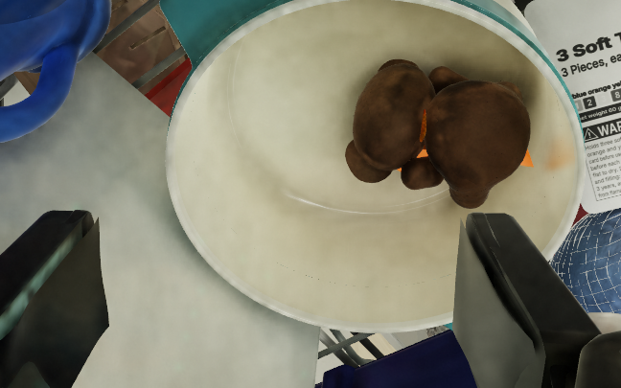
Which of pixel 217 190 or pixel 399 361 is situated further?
pixel 399 361

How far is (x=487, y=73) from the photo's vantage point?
238 millimetres

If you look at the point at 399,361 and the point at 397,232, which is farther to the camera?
the point at 399,361

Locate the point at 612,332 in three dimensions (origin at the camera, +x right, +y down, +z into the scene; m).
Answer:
(0.029, 0.013, 0.066)

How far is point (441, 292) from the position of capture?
0.24 m

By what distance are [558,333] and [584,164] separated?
132 mm

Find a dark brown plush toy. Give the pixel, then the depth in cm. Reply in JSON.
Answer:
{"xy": [475, 147], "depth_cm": 21.5}

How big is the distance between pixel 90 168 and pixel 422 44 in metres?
0.12

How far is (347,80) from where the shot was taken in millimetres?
245

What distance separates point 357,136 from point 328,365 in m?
1.30

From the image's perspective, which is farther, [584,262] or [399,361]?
[399,361]

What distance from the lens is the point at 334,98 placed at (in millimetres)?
250

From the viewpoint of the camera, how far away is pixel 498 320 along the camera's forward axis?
84 mm

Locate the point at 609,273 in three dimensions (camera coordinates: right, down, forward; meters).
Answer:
(0.099, 0.026, 0.224)

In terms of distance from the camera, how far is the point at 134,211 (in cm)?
22.1

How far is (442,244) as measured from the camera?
26.1 centimetres

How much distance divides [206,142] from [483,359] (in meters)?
0.17

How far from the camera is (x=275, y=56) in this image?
242 mm
